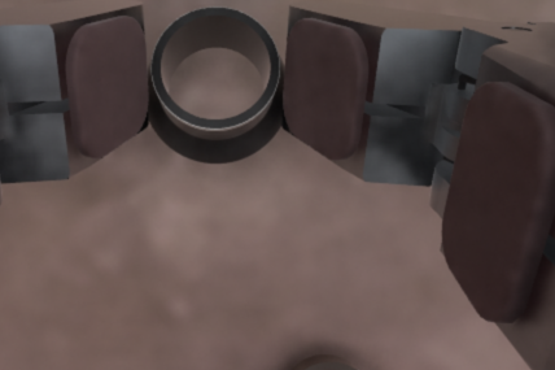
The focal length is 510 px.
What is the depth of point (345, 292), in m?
0.192
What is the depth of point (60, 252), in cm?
19.1
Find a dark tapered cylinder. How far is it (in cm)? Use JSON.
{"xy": [212, 135], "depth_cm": 14.1}
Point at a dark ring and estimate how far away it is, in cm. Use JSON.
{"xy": [309, 362], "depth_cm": 18.4}
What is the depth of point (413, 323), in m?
0.191
